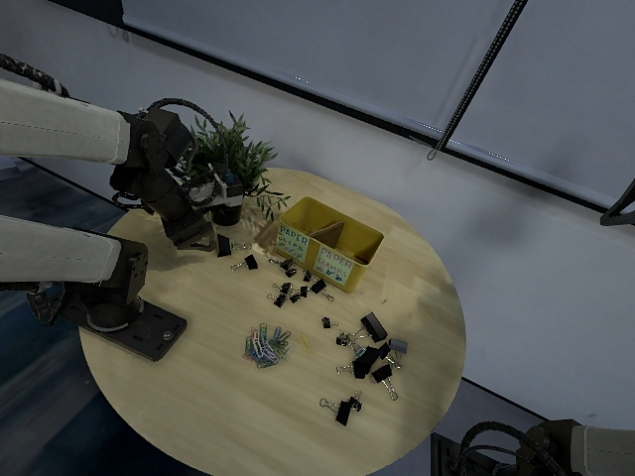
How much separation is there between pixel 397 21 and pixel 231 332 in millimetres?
755

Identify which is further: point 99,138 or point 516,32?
point 516,32

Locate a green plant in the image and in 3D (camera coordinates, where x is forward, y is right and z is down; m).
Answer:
[254, 171], at (0.560, -0.130, -0.138)

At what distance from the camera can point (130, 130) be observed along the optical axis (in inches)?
11.79

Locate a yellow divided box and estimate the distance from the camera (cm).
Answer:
[305, 215], 67.7 cm

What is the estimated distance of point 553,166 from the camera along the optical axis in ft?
2.183

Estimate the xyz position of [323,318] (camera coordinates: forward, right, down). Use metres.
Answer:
(0.511, 0.012, 0.152)

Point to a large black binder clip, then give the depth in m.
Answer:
(221, 252), 0.586 m

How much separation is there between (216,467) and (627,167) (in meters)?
0.977

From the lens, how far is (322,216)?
2.148 ft

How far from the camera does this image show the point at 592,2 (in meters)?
0.506

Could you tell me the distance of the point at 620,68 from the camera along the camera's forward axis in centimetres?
53.9

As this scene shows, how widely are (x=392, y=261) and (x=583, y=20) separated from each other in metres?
0.601

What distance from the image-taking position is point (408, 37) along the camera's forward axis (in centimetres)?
63.4

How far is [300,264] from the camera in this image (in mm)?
602

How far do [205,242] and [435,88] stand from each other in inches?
25.91

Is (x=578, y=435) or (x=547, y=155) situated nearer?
(x=578, y=435)

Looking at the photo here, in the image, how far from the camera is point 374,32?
65.2cm

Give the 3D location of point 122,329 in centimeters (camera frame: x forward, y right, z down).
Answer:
(40.1, -28.7, 13.5)

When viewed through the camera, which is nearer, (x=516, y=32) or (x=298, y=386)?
(x=298, y=386)
